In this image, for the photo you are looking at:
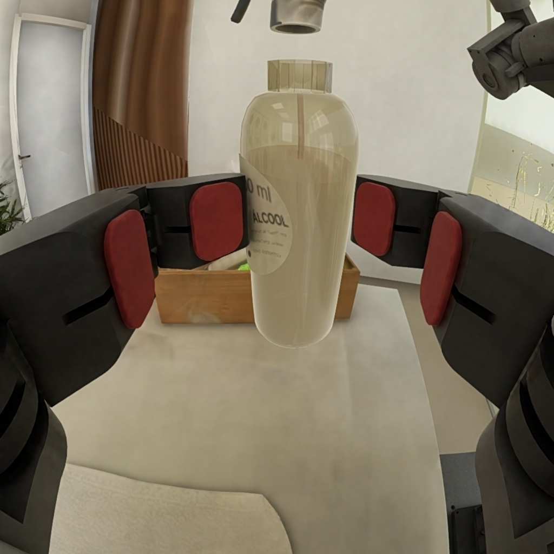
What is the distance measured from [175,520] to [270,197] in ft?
0.694

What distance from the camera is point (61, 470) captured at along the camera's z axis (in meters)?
0.037

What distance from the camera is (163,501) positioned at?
0.141 m

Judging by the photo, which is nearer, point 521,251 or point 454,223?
point 521,251

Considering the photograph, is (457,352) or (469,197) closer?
(457,352)

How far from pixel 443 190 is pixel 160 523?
0.255 metres

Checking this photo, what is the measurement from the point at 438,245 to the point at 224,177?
96 mm

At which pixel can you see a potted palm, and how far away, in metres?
(2, 229), 1.066 metres

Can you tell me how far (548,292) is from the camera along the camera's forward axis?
0.039m

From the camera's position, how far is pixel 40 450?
33 millimetres

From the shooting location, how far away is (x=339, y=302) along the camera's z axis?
1.049ft

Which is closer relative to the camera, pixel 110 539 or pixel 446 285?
pixel 446 285

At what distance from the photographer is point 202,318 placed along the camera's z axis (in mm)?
309

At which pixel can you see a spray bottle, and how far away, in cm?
(308, 221), 13.4 cm

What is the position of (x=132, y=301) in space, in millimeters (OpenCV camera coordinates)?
(-42, 7, 75)

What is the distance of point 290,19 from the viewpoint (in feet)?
0.384

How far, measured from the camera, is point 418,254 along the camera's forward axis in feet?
0.399

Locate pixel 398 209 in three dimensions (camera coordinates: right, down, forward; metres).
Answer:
(0.054, -0.030, 0.115)
